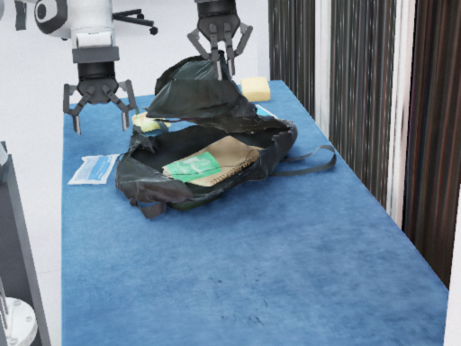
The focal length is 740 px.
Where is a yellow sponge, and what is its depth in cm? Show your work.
Pixel: (249, 86)
Opposite edges: (241, 90), (269, 88)
Size in pixels = √((269 - 241)² + (90 - 88)²) = 28 px
True size ≈ 7.0 cm
Depth = focal length · true size / size in pixels = 740 · 7.0 / 28 = 185.0 cm
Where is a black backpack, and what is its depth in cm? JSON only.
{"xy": [196, 87], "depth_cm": 149.1}
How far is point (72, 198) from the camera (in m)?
1.481
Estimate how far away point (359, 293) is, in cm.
116.1
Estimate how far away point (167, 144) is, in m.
1.668
